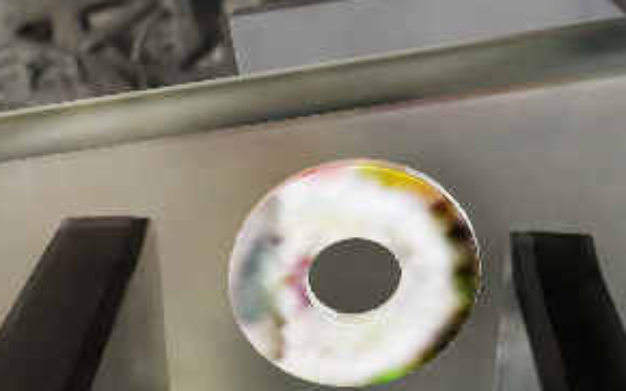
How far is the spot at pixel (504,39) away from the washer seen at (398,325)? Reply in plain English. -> They're about 3.0 centimeters apart.
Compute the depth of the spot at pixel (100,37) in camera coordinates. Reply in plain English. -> Depth: 95.1 centimeters.
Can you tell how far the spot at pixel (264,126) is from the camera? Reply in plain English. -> Roughly 9.3 centimeters.
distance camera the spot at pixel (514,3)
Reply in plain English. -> Around 88.3 centimeters.
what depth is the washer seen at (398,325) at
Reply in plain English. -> 9.6 centimeters from the camera.
